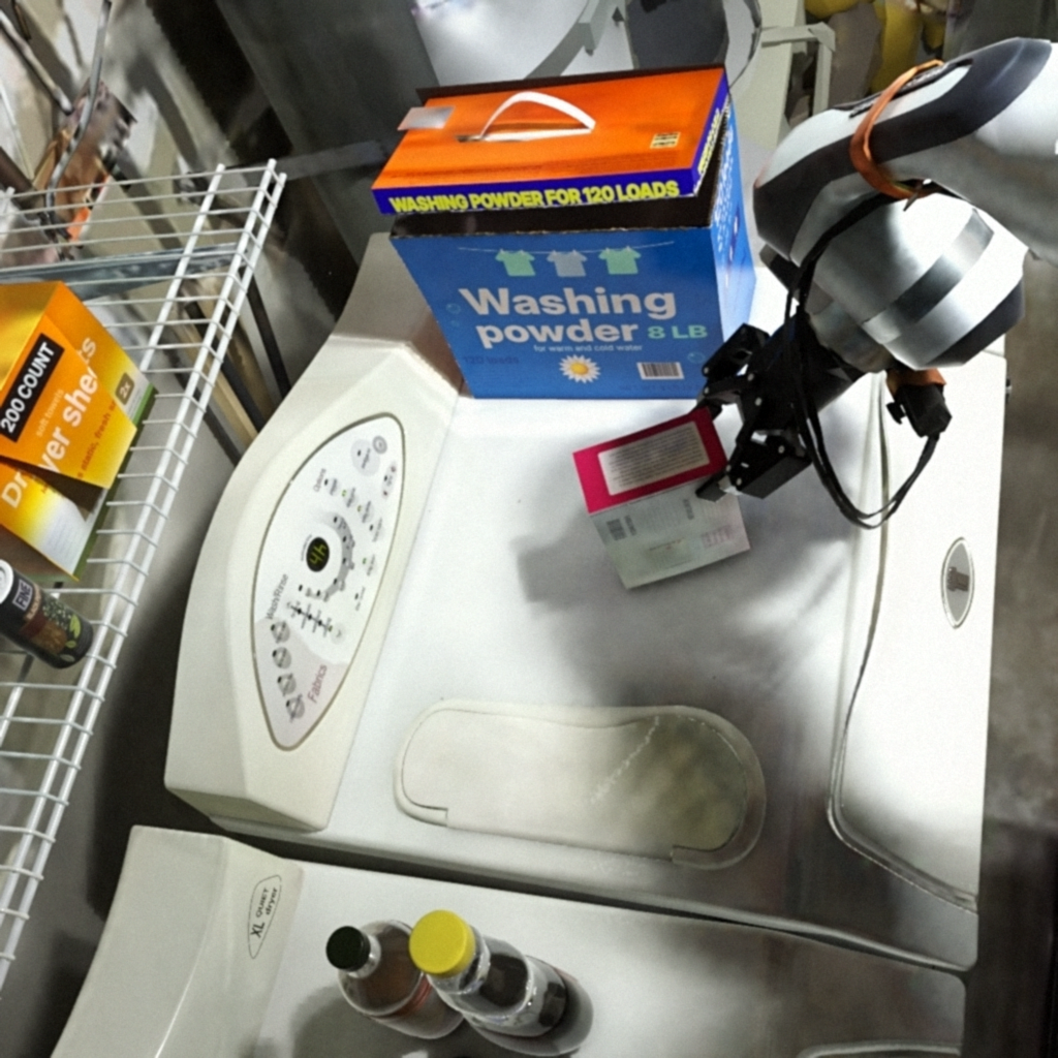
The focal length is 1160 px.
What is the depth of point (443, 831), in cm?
101.4
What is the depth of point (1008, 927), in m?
1.69
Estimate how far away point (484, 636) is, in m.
1.10
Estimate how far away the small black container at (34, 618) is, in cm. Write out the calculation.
Physical size ≈ 4.0 cm
Endpoints: (16, 645), (51, 595)
Size in the image = √((51 − 16)² + (645 − 595)²) = 61 px
Depth = focal length × physical size / size in the image = 1160 × 4.0 / 61 = 76.1 cm
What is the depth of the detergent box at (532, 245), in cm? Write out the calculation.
Physical size ≈ 33.3 cm
Endpoints: (401, 257), (745, 227)
Size in the image = √((745 − 401)² + (257 − 227)²) = 345 px
Depth = focal length × physical size / size in the image = 1160 × 33.3 / 345 = 112.0 cm
